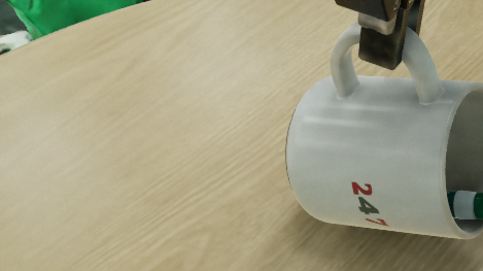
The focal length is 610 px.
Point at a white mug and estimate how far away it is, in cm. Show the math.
Position in the image: (375, 140)
Edge pixels: (386, 229), (411, 29)
Size in the image = √((411 − 386)² + (229 − 29)²) = 202 px
Physical size ≈ 11.6 cm
Depth = focal length × physical size / size in the image = 610 × 11.6 / 202 = 35.0 cm
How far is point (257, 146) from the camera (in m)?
0.48
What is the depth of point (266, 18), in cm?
60.9
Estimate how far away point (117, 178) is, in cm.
46.8
